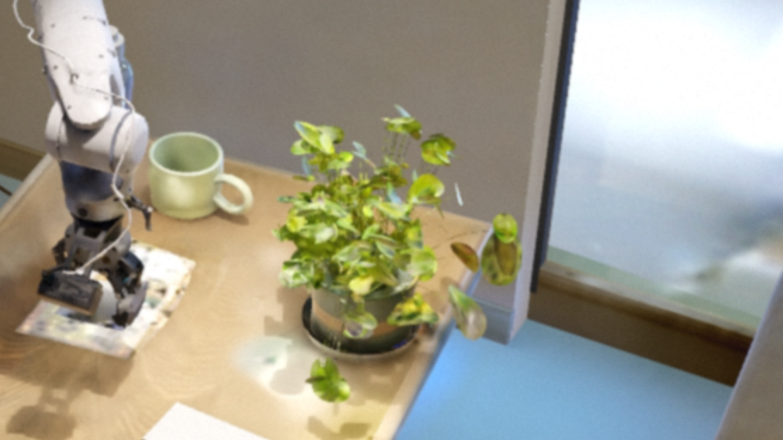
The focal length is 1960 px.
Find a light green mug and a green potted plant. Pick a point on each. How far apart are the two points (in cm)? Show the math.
Light green mug: at (191, 191), depth ≈ 267.4 cm
Green potted plant: at (369, 294), depth ≈ 245.4 cm
Gap across the image ≈ 28.6 cm
Depth gap = 267.4 - 245.4 = 22.0 cm
Straight-line distance = √(gap across the image² + depth gap²) = √(28.6² + 22.0²) = 36.1 cm
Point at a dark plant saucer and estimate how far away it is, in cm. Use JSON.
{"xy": [394, 352], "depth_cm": 250.5}
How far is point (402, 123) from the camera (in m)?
2.393
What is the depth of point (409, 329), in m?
2.534
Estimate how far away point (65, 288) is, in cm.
225.0
